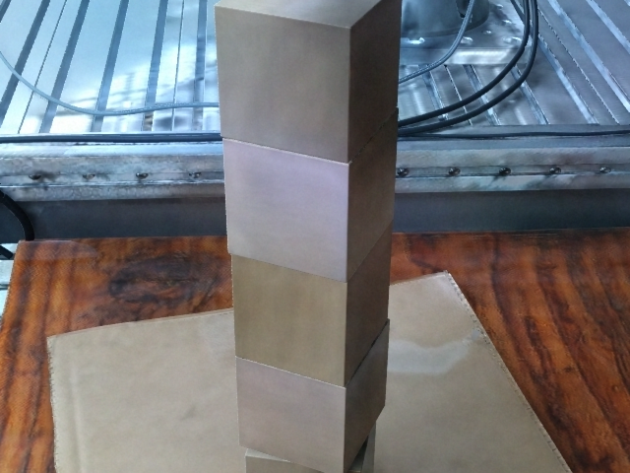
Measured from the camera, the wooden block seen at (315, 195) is 453 mm away.
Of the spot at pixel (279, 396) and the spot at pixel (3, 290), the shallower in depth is the spot at pixel (279, 396).
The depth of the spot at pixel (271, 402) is 529 mm.
